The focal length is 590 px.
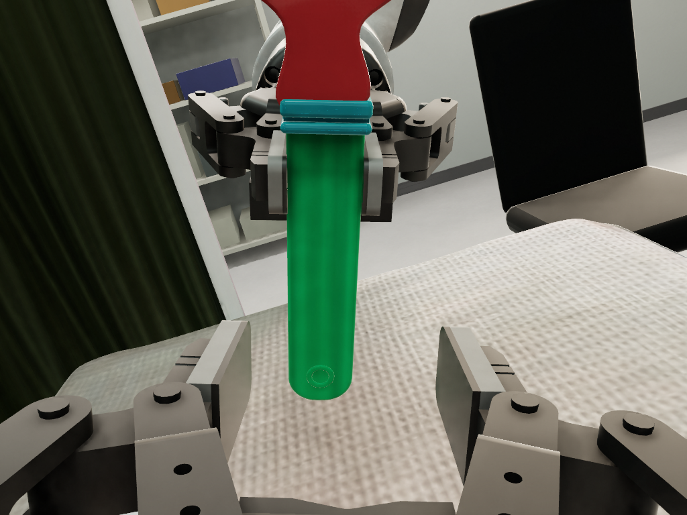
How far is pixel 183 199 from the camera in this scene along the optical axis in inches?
38.52

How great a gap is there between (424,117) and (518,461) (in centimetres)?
19.8

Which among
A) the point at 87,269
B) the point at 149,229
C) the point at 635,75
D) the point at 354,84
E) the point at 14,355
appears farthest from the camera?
the point at 635,75

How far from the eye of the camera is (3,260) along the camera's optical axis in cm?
70.0

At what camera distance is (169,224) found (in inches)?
37.49

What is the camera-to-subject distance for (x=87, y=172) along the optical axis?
2.688 ft

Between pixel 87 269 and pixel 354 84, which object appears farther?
pixel 87 269

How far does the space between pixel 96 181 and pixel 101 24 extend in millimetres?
238

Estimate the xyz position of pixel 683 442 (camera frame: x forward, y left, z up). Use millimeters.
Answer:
(100, -57, -31)

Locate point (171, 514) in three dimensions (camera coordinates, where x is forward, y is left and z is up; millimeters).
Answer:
(72, 21, -31)

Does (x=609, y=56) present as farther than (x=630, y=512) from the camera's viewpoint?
Yes

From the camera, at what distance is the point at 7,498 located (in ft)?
0.281

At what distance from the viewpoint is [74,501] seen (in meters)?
0.102

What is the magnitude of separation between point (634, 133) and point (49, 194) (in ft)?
4.480

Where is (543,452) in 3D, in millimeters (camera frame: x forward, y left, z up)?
(87, -29, -29)

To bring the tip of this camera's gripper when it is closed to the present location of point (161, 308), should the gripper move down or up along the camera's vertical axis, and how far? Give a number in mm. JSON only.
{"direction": "down", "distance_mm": 52}

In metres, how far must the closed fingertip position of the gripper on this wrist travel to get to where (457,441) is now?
0.035

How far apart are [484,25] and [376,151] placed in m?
1.304

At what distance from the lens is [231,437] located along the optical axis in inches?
5.16

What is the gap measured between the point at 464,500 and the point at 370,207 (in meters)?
0.145

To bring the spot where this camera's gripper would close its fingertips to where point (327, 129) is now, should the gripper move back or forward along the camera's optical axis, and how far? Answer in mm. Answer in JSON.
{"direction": "forward", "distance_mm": 46}

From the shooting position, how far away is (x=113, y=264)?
0.844 metres

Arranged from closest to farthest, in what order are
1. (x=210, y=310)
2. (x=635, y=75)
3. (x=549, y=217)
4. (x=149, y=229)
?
(x=149, y=229) → (x=210, y=310) → (x=549, y=217) → (x=635, y=75)

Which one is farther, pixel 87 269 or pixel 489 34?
pixel 489 34

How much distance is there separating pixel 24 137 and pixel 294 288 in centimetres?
65.1

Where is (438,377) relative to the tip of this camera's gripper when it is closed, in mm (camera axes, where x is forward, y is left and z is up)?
(3, -25, -4)

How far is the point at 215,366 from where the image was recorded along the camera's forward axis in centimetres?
12.4
